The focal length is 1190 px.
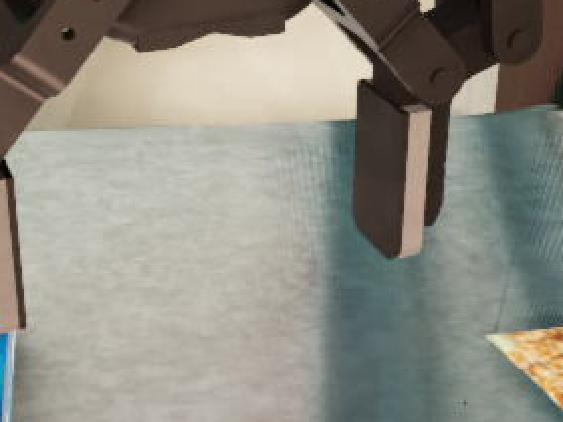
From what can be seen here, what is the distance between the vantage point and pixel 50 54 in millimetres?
217

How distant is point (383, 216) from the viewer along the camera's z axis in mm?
279

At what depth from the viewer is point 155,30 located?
0.230 metres

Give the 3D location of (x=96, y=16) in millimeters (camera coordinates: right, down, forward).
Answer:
(-34, -36, 217)

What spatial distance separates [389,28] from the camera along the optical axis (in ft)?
0.798

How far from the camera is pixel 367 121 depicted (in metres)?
0.278

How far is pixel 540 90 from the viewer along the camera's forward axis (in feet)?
5.104

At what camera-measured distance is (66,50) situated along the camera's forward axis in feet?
0.714

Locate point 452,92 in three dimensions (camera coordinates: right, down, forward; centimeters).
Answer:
(3.6, -2.6, 26.2)

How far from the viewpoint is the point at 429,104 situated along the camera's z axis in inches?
10.28

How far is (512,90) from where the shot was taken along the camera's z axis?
5.666 ft
